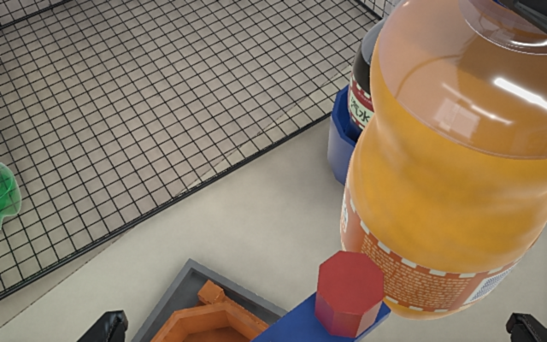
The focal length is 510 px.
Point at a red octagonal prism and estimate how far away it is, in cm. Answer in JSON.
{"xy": [354, 279], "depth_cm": 13.4}
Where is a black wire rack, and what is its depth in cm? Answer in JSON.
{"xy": [373, 14], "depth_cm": 47.5}
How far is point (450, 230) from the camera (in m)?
0.13
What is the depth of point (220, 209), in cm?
37.6
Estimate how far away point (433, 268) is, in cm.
14.6
